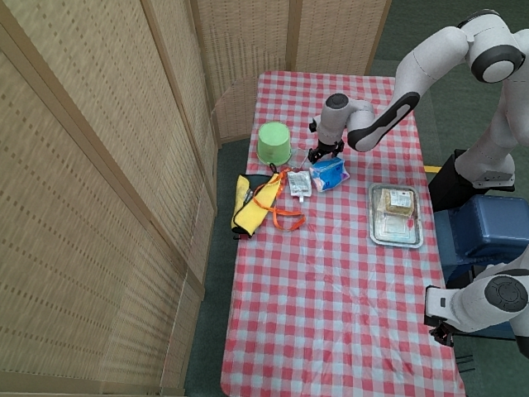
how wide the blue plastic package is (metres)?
~0.13 metres
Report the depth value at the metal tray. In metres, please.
~1.30 metres
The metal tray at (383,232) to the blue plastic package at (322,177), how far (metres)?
~0.30 metres
